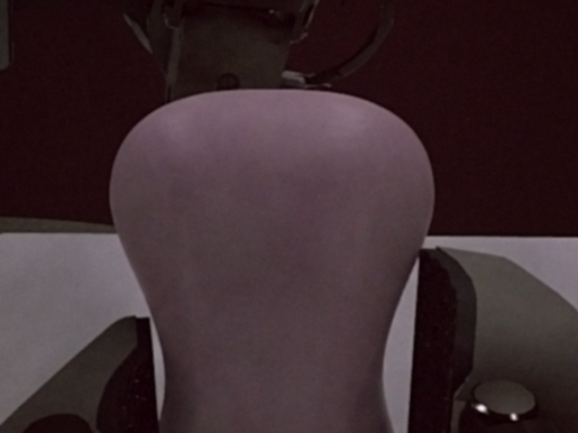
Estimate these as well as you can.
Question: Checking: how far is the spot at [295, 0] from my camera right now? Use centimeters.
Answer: The camera sees the spot at [295, 0] at a depth of 24.9 centimetres.

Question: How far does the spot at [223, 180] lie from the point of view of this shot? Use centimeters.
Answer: The picture puts the spot at [223, 180] at a depth of 11.1 centimetres.

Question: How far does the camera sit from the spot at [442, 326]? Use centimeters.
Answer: The spot at [442, 326] sits 11.1 centimetres from the camera.

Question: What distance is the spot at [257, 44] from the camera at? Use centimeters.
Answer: Along the camera's viewing axis, the spot at [257, 44] is 26.3 centimetres out.

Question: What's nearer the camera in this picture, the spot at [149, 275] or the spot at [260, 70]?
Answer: Between the spot at [149, 275] and the spot at [260, 70], the one that comes first in depth is the spot at [149, 275].

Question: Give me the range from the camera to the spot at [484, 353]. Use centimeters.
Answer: From the viewpoint of this photo, the spot at [484, 353] is 9.7 centimetres away.

